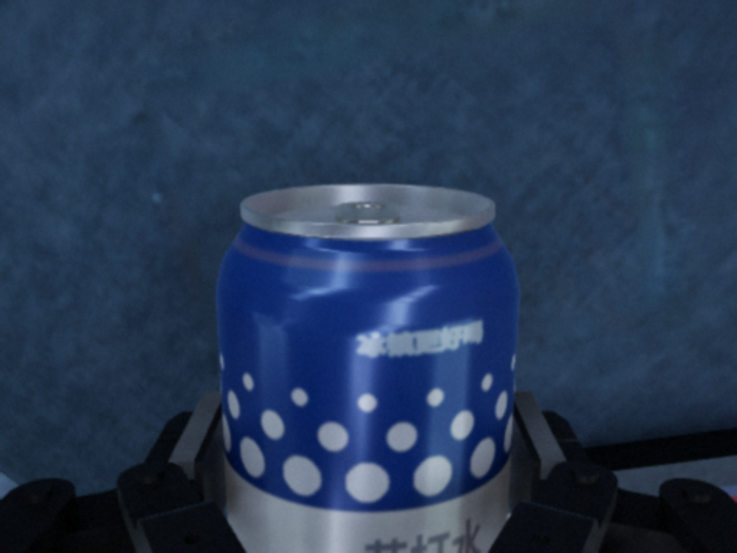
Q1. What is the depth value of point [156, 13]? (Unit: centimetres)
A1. 23.0cm

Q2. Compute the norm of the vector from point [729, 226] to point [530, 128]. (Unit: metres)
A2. 0.071m

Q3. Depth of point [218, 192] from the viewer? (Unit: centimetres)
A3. 24.4cm

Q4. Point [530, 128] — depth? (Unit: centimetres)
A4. 23.3cm

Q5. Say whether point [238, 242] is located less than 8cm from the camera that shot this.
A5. No

